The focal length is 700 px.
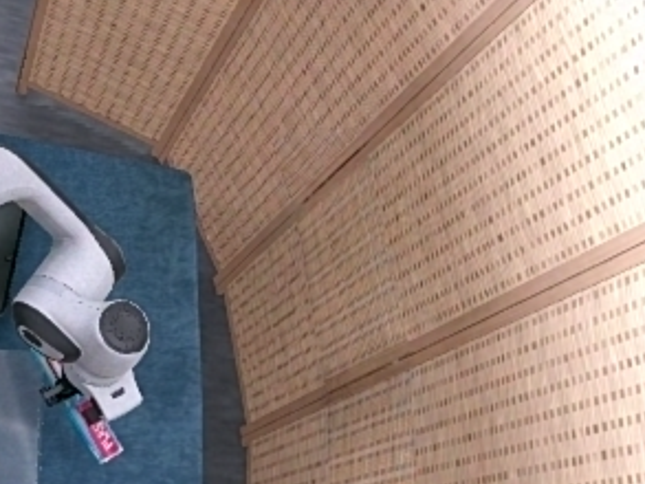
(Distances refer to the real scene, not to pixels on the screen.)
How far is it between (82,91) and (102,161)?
0.847 m

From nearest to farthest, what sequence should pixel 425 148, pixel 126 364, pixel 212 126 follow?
pixel 126 364, pixel 425 148, pixel 212 126

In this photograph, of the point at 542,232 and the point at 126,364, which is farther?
the point at 542,232

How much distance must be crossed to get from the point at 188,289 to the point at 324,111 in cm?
57.5

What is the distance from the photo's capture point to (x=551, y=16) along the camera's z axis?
4.186 feet

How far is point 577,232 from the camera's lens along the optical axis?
1194 millimetres

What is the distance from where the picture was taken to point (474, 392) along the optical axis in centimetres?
131.6

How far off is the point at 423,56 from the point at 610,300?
2.138 feet

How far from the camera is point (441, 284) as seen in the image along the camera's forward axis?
1.449 m

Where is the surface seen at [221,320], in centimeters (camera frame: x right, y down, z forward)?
(-34.3, 26.5, 232.1)

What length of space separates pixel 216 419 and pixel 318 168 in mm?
868

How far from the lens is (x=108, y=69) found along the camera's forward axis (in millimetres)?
2161

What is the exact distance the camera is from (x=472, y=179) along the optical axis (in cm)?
139.8

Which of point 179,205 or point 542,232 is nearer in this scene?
point 542,232

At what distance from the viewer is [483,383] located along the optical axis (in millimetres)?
1303

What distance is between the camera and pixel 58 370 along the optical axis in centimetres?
109.3

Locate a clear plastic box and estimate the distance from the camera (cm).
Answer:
[7,408], 110.7 cm

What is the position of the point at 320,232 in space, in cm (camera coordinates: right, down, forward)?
(-1.2, -1.8, 183.6)
